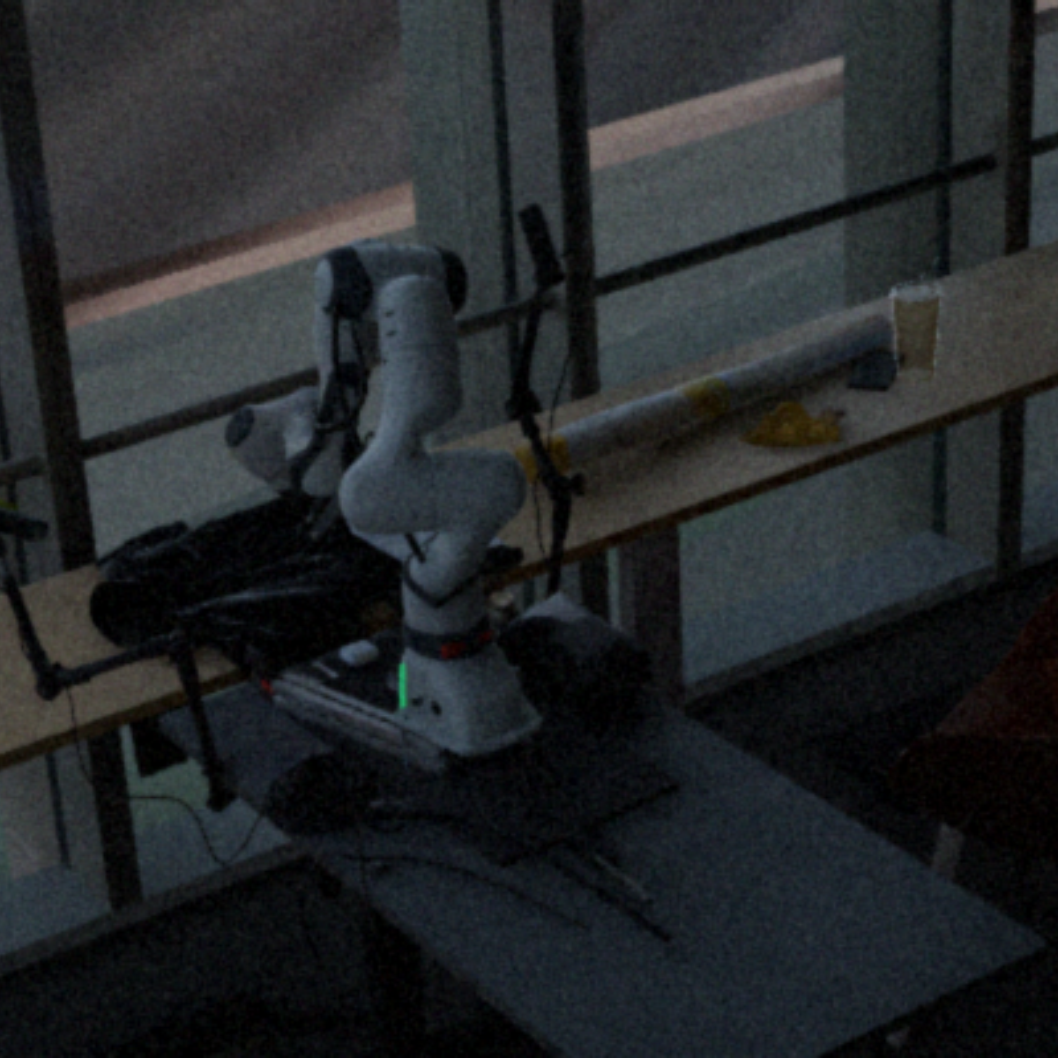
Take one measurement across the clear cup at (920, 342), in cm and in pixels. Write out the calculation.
Actual size ≈ 17.5 cm
Endpoints: (914, 280), (925, 380)
Size in the image = √((925 - 914)² + (380 - 280)²) = 101 px
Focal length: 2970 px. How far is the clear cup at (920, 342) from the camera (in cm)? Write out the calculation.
Distance from the camera = focal length · actual size / size in the image = 2970 · 17.5 / 101 = 514.6 cm
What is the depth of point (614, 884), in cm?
389.0
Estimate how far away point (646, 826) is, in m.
4.006
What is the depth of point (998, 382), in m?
5.158
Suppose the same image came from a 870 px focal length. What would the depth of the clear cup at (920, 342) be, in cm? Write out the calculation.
Distance from the camera = focal length · actual size / size in the image = 870 · 17.5 / 101 = 150.7 cm
